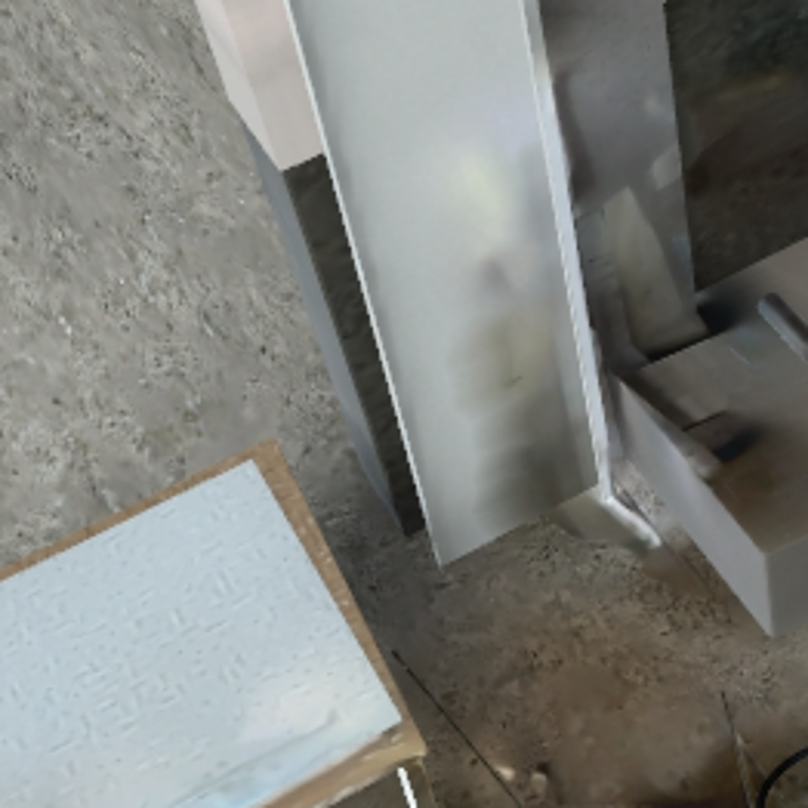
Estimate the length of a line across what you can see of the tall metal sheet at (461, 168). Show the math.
Real span ≈ 33.9 cm
Edges: (339, 202), (560, 141)
Span in the image = √((560 - 339)² + (202 - 141)²) = 229 px
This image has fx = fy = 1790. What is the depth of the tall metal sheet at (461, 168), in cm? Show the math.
Distance = focal length × real span / span in the image = 1790 × 33.9 / 229 = 265.0 cm
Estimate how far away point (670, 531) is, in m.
3.13
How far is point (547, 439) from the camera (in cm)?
308.1
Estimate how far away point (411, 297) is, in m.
2.74
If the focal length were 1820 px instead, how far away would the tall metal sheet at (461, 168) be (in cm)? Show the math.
Distance = focal length × real span / span in the image = 1820 × 33.9 / 229 = 269.4 cm
